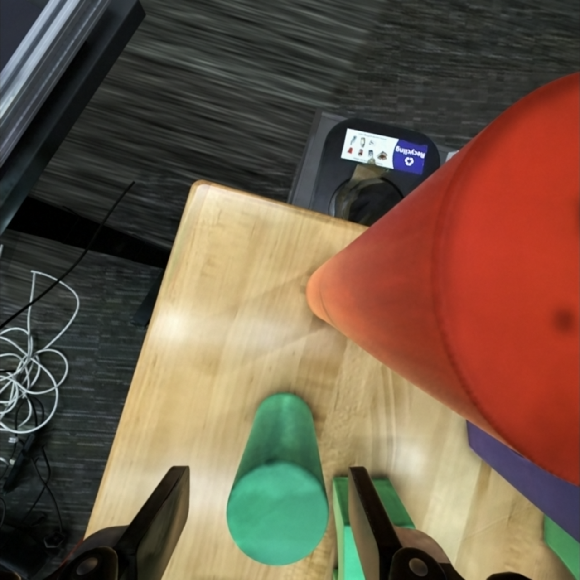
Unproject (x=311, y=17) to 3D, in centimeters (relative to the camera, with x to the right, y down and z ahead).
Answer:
(9.5, -122.7, 118.3)

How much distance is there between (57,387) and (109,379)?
0.215 m

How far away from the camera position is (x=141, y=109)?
1164 millimetres

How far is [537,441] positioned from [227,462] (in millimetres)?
190

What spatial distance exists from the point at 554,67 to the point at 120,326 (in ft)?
7.349

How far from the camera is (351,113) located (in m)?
1.168

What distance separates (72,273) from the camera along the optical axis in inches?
44.69

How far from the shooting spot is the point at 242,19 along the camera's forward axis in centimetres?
118.2

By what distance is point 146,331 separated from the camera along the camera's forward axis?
112.7 cm

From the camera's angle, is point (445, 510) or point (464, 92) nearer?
point (445, 510)

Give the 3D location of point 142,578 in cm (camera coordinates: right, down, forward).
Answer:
(-4.0, 7.8, 7.1)

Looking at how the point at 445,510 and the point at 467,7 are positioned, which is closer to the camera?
the point at 445,510

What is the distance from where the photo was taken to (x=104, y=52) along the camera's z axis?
11.88 inches

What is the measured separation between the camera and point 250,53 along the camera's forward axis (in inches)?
46.29

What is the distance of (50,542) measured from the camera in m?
1.006

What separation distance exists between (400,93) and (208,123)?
865mm
